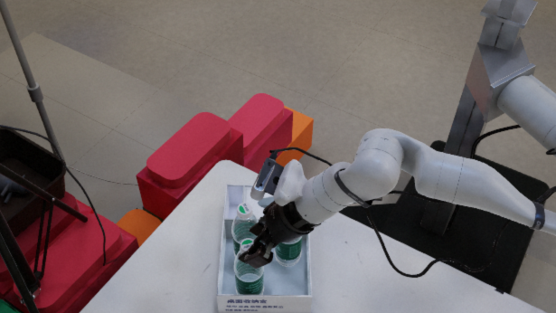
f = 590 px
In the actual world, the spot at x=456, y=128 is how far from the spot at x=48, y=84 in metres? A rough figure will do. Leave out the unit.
1.8
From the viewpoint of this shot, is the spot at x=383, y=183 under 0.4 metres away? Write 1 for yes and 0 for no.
0
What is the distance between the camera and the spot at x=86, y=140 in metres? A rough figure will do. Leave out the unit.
2.4
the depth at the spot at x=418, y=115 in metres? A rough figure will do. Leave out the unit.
2.5
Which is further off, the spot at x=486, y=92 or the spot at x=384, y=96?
spot at x=384, y=96
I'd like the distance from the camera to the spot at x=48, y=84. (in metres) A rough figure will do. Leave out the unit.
2.6
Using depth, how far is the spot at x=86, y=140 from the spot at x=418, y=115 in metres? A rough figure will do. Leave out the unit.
1.4
